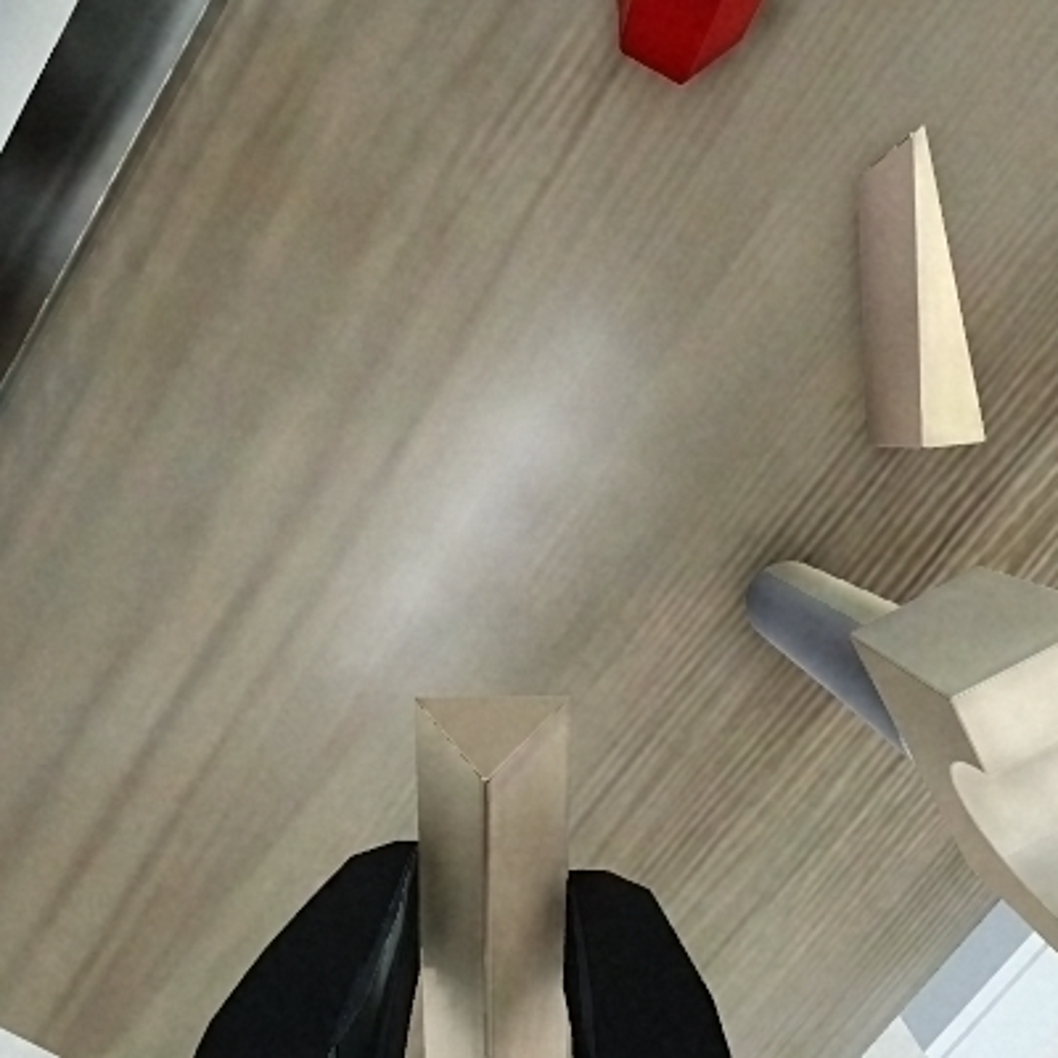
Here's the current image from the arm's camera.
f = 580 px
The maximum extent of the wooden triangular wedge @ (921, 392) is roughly 8.8 centimetres.
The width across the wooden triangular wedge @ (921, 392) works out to 2.8 centimetres.
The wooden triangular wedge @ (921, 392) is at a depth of 17.1 centimetres.
